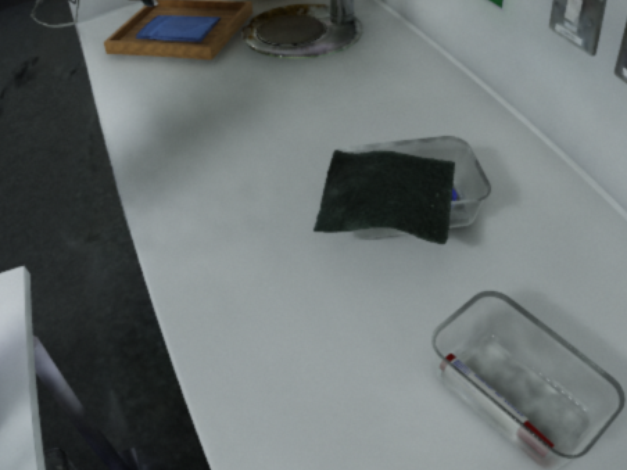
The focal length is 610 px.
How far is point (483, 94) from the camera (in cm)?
90.3
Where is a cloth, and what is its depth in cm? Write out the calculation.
Location: (390, 185)
Opposite edges: (323, 188), (451, 201)
Size in pixels = √((451 - 323)² + (201 - 188)²) = 129 px
Real size ≈ 14.2 cm
Distance from the camera = focal length · real size / size in pixels = 610 · 14.2 / 129 = 67.1 cm
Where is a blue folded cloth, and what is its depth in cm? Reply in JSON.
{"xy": [190, 28], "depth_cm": 103.5}
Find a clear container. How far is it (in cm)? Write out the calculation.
Location: (523, 347)
Opposite edges: (485, 420), (559, 335)
Size in pixels = √((559 - 485)² + (420 - 335)²) = 113 px
Real size ≈ 10.5 cm
Distance from the camera = focal length · real size / size in pixels = 610 · 10.5 / 113 = 56.7 cm
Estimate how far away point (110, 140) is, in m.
0.847
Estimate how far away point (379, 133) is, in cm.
83.6
